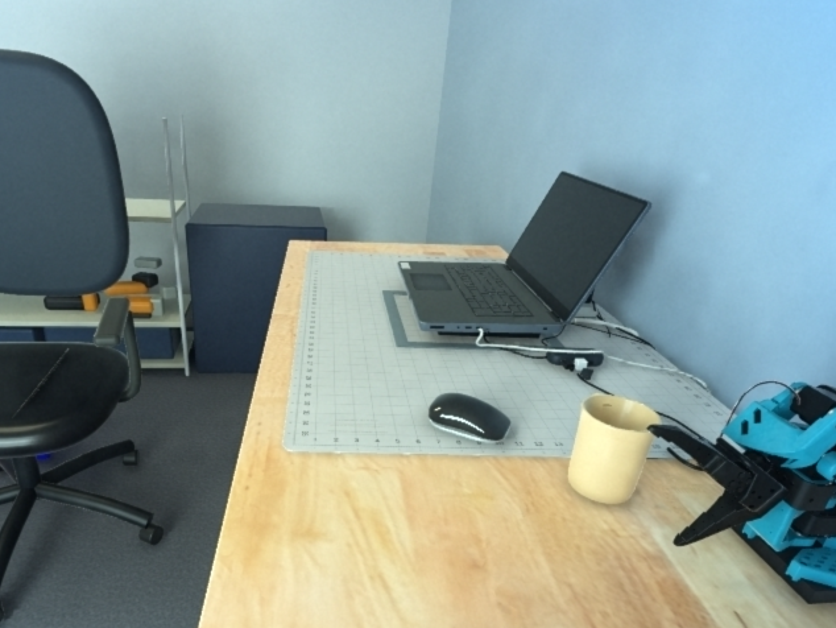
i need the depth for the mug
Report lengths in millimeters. 575
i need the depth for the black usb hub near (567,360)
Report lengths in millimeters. 915
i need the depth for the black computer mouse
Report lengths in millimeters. 719
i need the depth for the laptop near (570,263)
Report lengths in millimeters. 1028
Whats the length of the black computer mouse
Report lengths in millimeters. 102
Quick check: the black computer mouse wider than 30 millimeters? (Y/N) Y.
